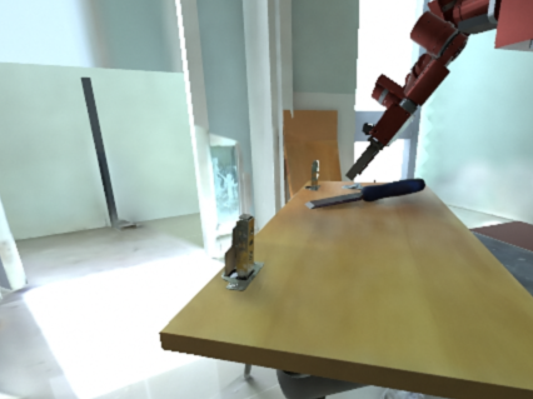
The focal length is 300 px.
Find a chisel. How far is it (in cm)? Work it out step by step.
Position in the image: (409, 186)
Endpoints: (306, 206), (425, 182)
Apparent size = √((425 − 306)² + (206 − 182)²) = 121 px
Actual size ≈ 24.5 cm
Distance from the camera = focal length × actual size ÷ apparent size = 300 × 24.5 ÷ 121 = 60.7 cm
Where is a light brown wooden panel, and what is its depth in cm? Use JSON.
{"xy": [464, 314], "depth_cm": 24.3}
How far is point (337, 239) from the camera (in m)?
0.40
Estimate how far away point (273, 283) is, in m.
0.29
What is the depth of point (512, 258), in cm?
37.9
